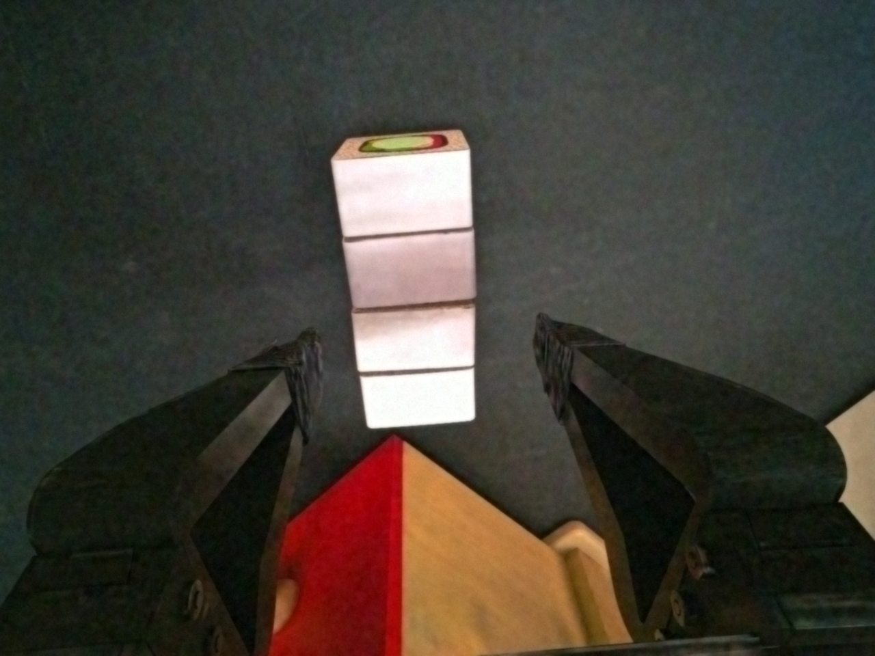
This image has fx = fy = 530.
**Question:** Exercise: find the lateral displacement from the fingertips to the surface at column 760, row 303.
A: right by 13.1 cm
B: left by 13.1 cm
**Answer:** A

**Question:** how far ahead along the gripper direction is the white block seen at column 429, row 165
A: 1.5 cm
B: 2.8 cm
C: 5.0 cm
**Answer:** A

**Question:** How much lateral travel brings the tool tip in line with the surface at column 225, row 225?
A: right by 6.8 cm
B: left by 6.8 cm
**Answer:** B

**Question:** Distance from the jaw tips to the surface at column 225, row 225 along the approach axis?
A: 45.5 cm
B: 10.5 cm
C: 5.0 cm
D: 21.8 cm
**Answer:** C

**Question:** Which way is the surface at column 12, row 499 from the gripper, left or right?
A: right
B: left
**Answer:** B

